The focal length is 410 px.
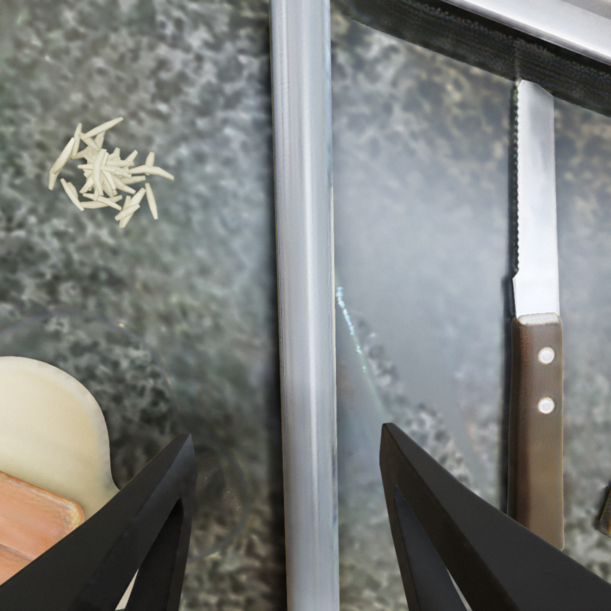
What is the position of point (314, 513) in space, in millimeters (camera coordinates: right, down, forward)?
(4, 85, 167)

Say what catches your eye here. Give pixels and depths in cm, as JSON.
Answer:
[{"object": "long grey cylinder", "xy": [315, 405], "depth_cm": 16.3}, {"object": "serrated knife", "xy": [536, 364], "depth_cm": 17.7}]

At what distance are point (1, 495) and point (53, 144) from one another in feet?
0.476

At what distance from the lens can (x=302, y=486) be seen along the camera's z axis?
16.7 cm

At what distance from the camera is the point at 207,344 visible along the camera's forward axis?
182mm

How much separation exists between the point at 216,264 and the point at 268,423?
2.98 inches

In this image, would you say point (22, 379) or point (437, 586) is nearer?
point (437, 586)

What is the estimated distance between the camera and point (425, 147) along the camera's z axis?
6.98 inches

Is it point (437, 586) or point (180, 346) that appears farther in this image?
point (180, 346)

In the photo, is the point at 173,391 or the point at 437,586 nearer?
the point at 437,586

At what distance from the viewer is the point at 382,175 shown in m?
0.178

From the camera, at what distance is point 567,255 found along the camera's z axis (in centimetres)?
18.5

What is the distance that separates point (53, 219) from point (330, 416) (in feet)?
0.469

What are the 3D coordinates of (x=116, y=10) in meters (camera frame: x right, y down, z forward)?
(-0.077, -0.120, 0.167)

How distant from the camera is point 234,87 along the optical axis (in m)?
0.172

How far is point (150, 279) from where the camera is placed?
0.178 metres

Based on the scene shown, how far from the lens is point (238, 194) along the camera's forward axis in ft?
0.578

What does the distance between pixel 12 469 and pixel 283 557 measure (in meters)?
0.126
